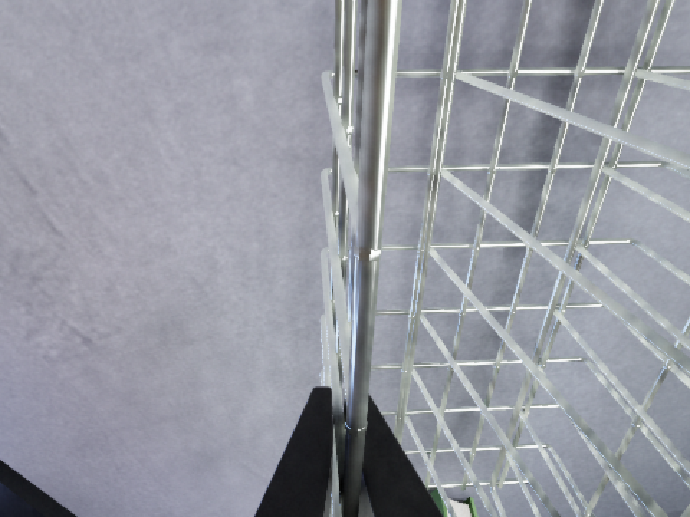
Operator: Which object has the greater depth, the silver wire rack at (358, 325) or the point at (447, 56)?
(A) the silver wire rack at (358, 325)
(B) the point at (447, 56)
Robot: B
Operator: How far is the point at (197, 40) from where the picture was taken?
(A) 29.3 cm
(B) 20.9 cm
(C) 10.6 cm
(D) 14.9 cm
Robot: D
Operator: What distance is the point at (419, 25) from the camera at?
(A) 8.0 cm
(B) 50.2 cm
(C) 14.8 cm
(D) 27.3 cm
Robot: C
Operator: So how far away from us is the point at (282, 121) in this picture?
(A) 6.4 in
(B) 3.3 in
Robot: A
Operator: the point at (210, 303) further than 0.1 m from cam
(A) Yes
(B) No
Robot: A
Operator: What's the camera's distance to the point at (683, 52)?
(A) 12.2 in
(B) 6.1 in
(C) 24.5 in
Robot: B
